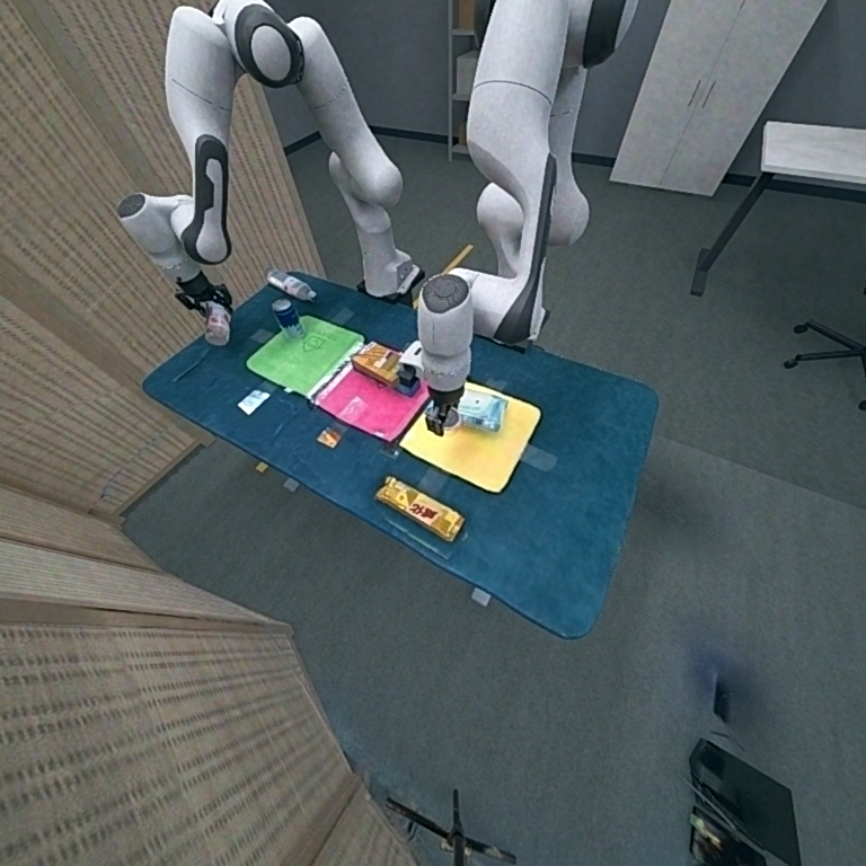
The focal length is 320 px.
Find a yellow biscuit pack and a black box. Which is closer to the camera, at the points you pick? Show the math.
Yellow biscuit pack: at (436, 523), depth ≈ 68.9 cm
Black box: at (756, 814), depth ≈ 92.5 cm
Depths: 68.9 < 92.5
Answer: yellow biscuit pack
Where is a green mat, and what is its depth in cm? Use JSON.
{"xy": [293, 363], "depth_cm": 102.3}
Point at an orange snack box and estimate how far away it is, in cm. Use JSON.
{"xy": [383, 361], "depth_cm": 90.7}
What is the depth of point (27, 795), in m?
0.35
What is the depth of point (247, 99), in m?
1.21
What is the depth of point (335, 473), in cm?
81.1
